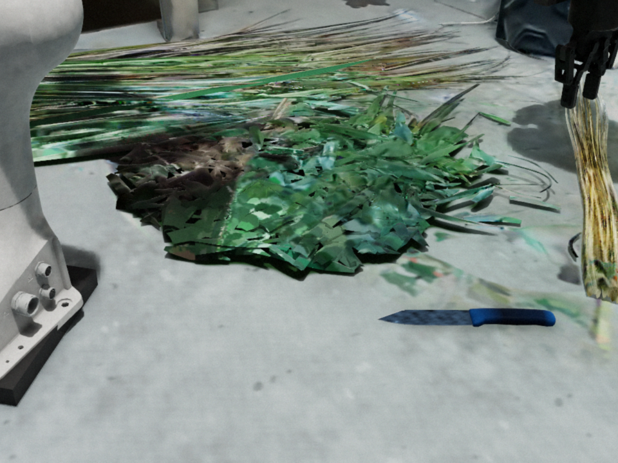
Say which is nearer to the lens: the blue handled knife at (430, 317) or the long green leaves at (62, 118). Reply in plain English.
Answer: The blue handled knife is closer.
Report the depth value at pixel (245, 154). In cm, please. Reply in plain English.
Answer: I'd say 114.1 cm.
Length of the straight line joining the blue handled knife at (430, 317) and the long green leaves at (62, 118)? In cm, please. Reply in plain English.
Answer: It's about 69.6 cm.
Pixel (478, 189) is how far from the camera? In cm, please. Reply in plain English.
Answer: Looks like 111.0 cm.
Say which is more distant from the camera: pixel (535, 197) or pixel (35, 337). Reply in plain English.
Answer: Pixel (535, 197) sits farther back.
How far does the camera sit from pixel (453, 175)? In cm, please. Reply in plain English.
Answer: Roughly 115.5 cm from the viewpoint.
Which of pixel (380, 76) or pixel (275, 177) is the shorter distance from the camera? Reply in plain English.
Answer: Pixel (275, 177).
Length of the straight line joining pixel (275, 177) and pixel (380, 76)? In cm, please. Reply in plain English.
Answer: It comes to 47.7 cm.
